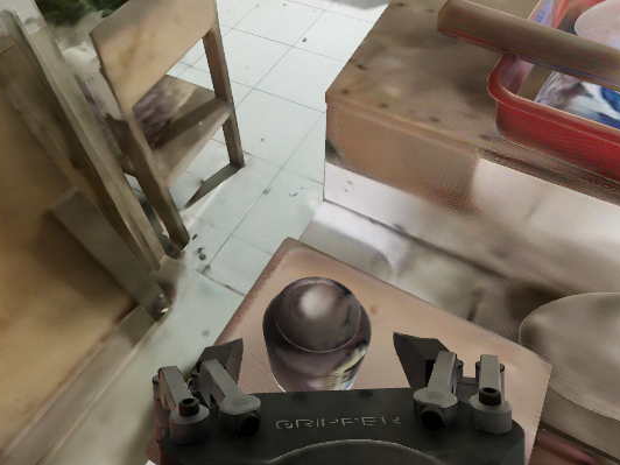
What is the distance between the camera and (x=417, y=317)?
0.930 ft

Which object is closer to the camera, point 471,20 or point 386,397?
point 386,397

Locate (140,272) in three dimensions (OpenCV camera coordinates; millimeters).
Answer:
(-489, 114, 1235)

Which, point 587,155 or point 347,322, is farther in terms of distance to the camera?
point 587,155

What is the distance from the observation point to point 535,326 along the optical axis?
409mm

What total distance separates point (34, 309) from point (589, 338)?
107.9 centimetres

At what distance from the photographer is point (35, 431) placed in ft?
3.67

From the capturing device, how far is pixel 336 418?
0.391ft

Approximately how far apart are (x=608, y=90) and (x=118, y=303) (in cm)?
121.4

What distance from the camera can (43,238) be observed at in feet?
3.11

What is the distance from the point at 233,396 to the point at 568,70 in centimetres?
37.3

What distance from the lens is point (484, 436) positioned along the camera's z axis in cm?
11.0

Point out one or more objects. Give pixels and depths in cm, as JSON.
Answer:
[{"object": "dark domed cylinder", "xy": [314, 323], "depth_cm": 18.9}]

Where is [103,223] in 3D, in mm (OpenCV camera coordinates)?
(-512, -23, 1056)

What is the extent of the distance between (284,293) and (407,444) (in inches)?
3.98

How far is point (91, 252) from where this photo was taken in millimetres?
1054

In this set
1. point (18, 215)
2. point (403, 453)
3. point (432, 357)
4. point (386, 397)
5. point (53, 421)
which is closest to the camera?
point (403, 453)

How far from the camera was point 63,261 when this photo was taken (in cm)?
101.7
